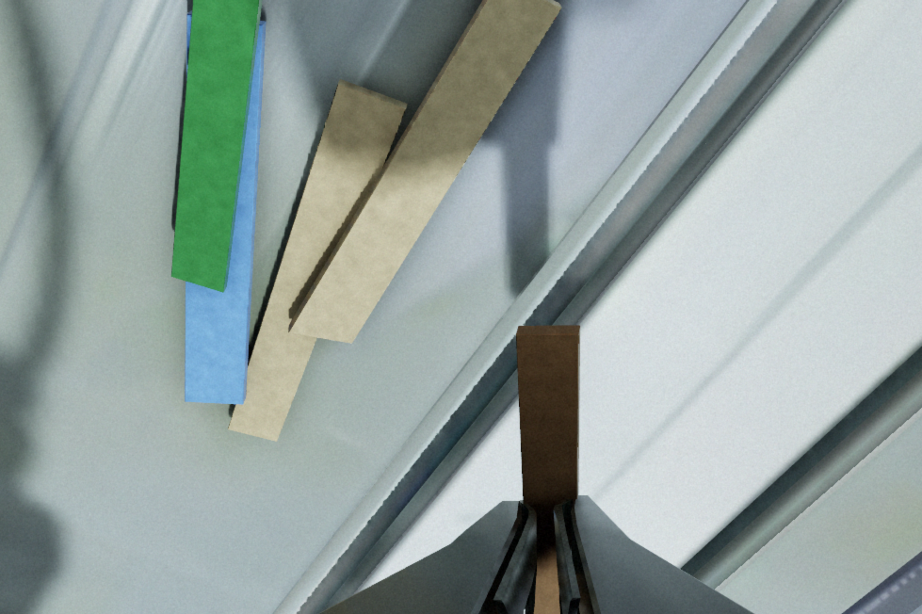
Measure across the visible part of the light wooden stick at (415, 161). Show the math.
True size ≈ 1.3 cm
Edge pixels: (394, 148), (451, 184)
Size in pixels = sqrt((451 - 394)^2 + (184 - 148)^2) = 67 px
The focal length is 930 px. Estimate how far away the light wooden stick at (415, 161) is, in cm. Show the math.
Depth = focal length * true size / size in pixels = 930 * 1.3 / 67 = 18.0 cm
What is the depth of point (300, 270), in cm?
19.5
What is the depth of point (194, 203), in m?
0.180
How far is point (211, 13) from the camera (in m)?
0.161
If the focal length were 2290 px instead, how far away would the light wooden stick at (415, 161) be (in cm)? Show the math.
Depth = focal length * true size / size in pixels = 2290 * 1.3 / 67 = 44.4 cm
